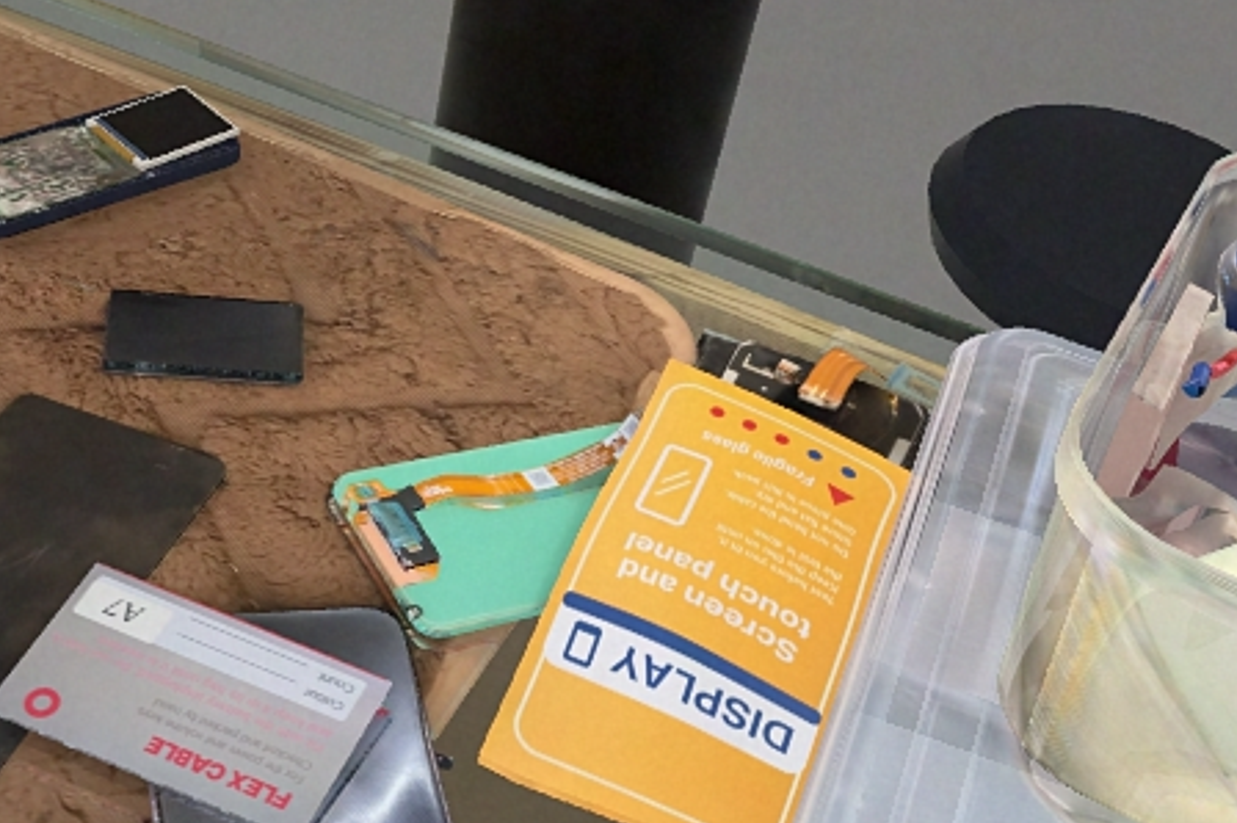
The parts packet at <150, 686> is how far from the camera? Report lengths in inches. Approx. 23 inches.
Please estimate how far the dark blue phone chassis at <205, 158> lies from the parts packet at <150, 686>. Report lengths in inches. Approx. 11 inches.
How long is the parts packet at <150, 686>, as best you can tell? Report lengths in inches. Approx. 4 inches.
